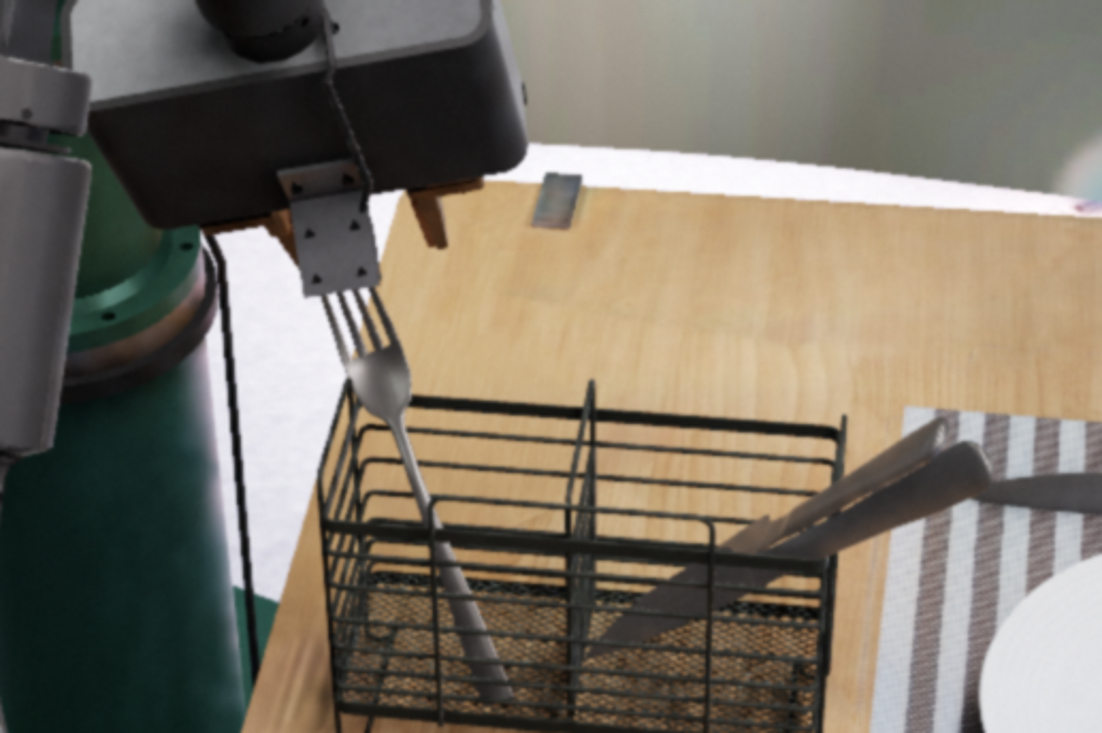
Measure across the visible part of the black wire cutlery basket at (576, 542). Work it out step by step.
Real size ≈ 20.3 cm
Edge pixels: (321, 549), (835, 596)
Apparent size = sqrt((835 - 321)^2 + (596 - 549)^2) = 516 px
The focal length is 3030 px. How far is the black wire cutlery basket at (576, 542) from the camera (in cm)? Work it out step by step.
Distance from the camera = focal length * real size / apparent size = 3030 * 20.3 / 516 = 119.2 cm
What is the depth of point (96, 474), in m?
1.402
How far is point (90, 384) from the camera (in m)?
1.359
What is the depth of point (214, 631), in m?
1.510
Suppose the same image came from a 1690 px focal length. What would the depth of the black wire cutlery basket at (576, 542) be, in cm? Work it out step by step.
Distance from the camera = focal length * real size / apparent size = 1690 * 20.3 / 516 = 66.5 cm
